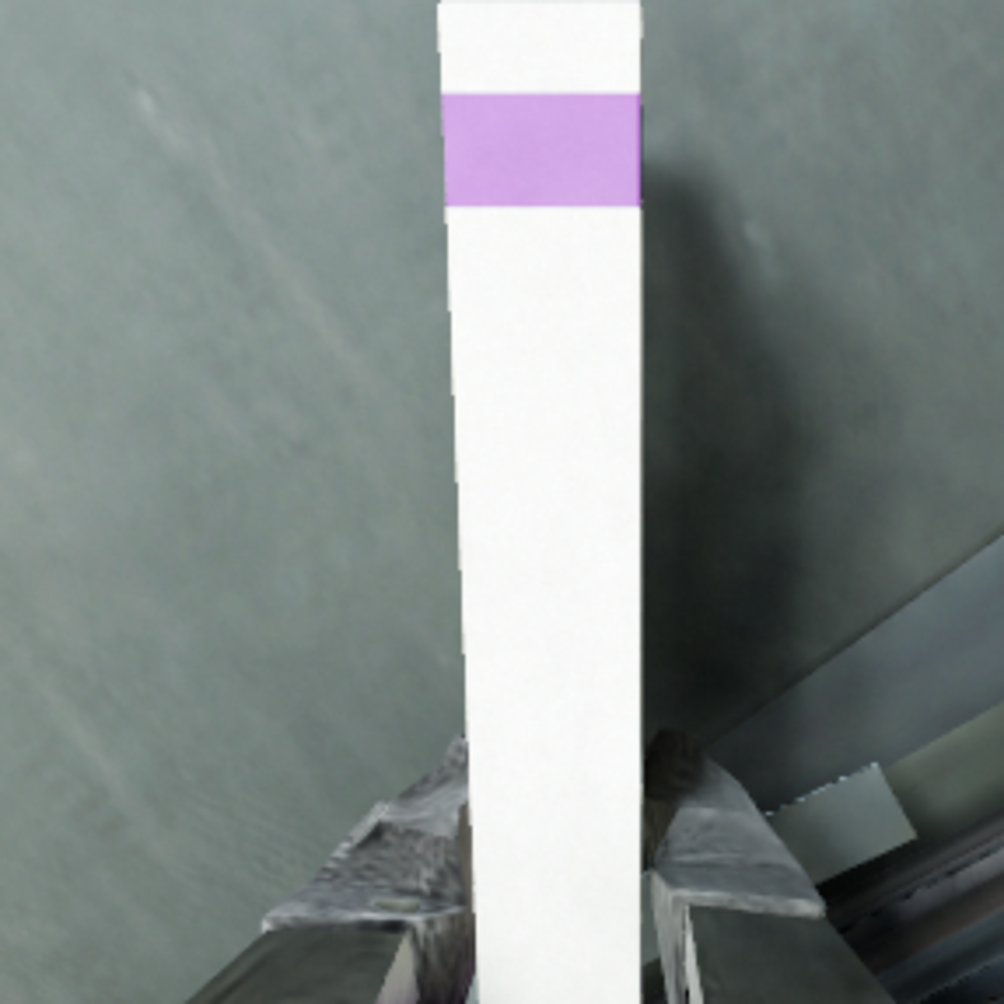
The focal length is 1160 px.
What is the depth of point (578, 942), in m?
0.098
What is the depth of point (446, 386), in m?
0.155
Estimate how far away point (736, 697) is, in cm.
16.6
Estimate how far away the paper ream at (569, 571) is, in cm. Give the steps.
Real span ≈ 1.4 cm
Edge pixels: (461, 571), (642, 571)
Span in pixels = 642 - 461 = 181 px
Distance = focal length × real span / span in pixels = 1160 × 1.4 / 181 = 9.0 cm
